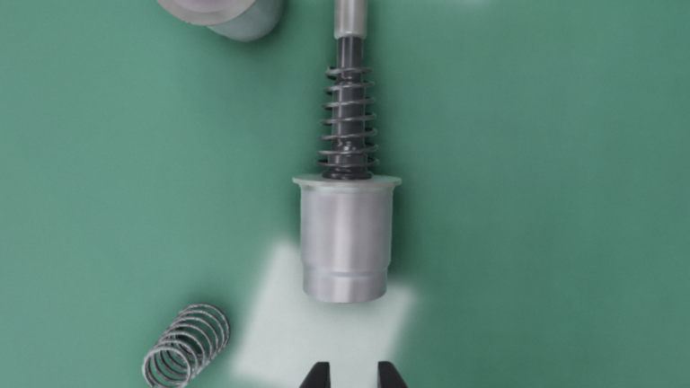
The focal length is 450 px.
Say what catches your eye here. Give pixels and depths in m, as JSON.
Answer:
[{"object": "coil spring", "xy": [325, 164], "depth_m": 0.122}, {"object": "cylinder", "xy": [357, 269], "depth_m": 0.118}]

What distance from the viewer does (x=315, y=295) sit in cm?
12.2

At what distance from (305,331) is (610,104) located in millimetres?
117

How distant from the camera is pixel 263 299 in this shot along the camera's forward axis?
0.483 ft

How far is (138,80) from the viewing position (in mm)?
141

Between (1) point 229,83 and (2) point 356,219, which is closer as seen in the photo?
(2) point 356,219

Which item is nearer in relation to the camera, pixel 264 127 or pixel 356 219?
pixel 356 219

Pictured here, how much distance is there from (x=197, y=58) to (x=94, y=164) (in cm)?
4.8

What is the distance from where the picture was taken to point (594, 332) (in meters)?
0.142

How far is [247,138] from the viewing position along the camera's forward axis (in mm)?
141

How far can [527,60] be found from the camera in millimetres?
133

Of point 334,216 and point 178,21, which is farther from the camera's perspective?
point 178,21

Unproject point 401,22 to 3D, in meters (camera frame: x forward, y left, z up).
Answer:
(0.134, -0.017, 0.051)

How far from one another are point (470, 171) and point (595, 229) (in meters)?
0.042

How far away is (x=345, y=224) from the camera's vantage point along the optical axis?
11.6 centimetres

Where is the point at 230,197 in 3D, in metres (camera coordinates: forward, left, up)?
(0.144, 0.037, -0.001)

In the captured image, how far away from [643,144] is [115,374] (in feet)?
0.607

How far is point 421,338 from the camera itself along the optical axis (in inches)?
5.73
